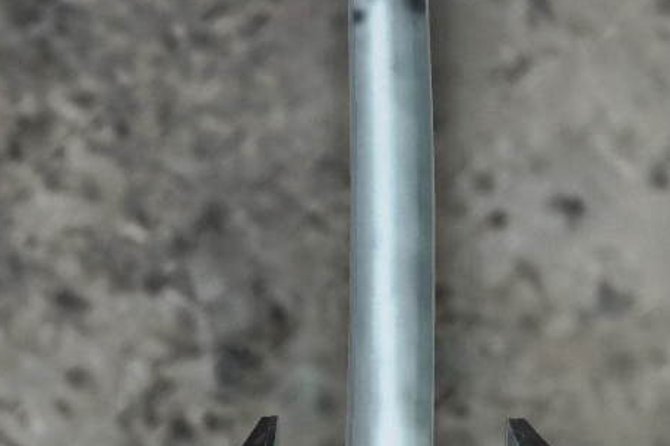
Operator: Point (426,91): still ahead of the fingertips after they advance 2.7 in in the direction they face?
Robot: Nope
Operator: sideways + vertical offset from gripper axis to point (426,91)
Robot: 0.3 in to the right, 1.7 in up
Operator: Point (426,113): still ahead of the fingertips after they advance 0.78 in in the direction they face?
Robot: Yep
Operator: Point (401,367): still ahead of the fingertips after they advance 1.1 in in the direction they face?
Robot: Nope
